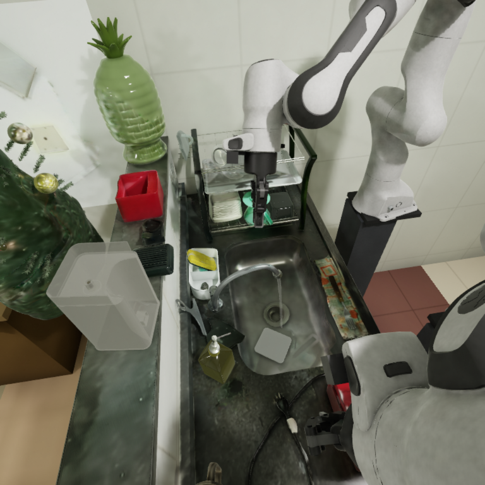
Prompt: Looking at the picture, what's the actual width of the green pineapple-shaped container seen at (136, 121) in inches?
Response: About 7.7 inches

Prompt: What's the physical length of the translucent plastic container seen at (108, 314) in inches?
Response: About 9.1 inches

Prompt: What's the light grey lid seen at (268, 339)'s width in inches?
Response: About 4.1 inches

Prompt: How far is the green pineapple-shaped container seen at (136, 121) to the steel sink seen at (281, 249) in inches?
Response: About 28.5 inches

